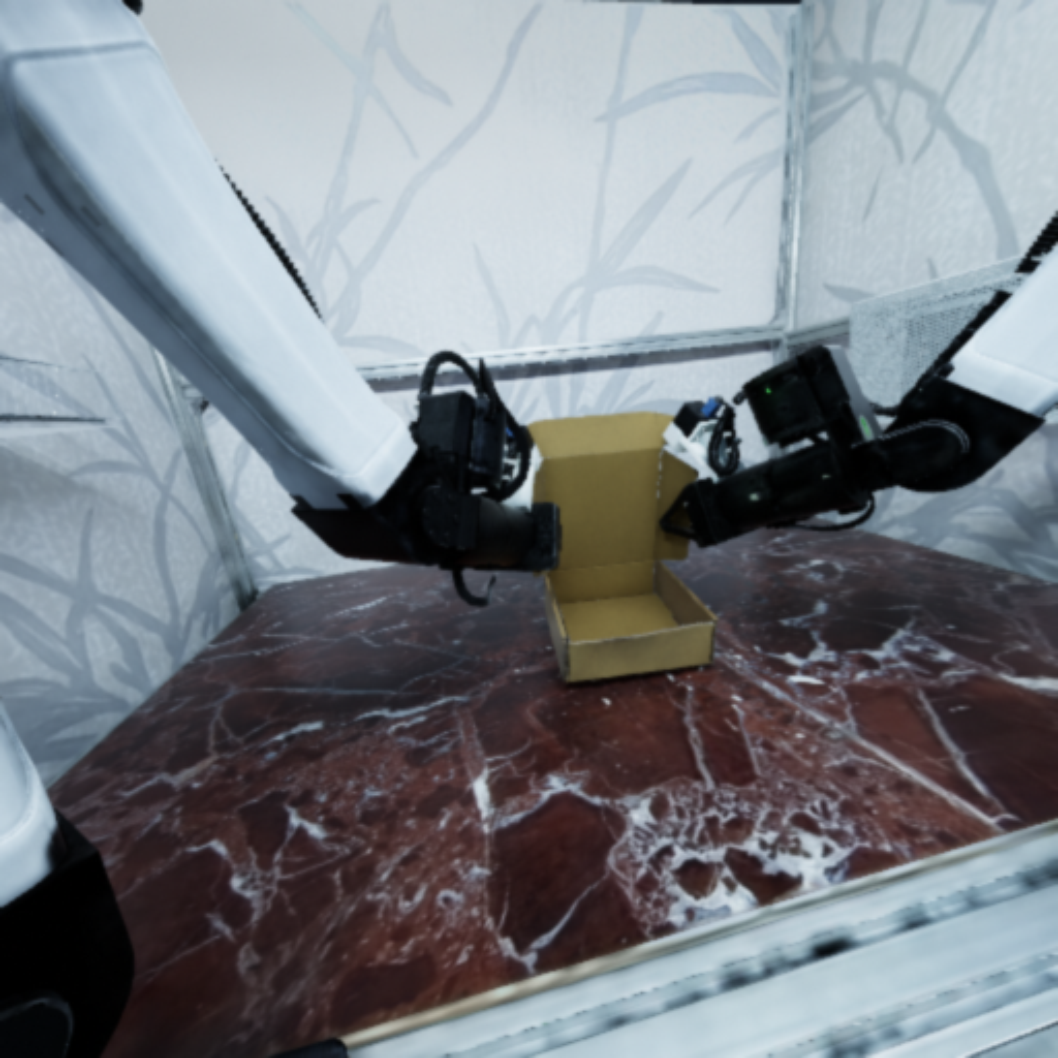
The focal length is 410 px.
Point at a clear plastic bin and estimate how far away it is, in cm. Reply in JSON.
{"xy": [23, 412], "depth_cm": 36.6}
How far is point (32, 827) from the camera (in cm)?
11.1
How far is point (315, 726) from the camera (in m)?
0.406
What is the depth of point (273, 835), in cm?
29.8
